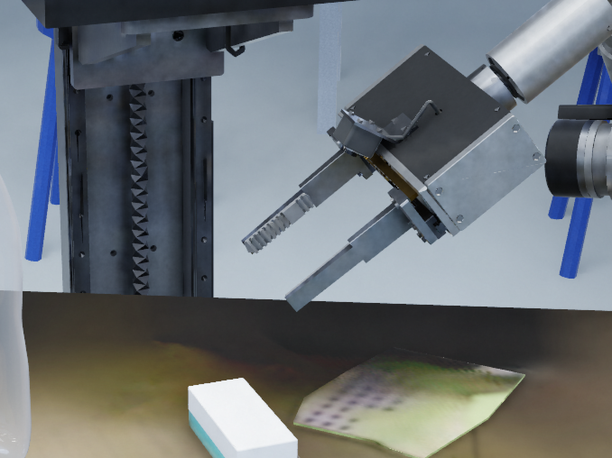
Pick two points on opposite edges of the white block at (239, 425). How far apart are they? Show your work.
Real span ~ 4.9 cm
Edge pixels: (215, 444), (267, 405)
Span in pixels = sqrt((267 - 215)**2 + (444 - 405)**2) = 65 px
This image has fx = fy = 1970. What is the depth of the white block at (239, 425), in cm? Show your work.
Distance = focal length * real span / span in pixels = 1970 * 4.9 / 65 = 148.5 cm
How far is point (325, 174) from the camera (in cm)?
137.1
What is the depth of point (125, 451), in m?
1.444
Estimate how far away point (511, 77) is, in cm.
129.9
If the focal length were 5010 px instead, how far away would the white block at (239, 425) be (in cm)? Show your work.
Distance = focal length * real span / span in pixels = 5010 * 4.9 / 65 = 377.7 cm
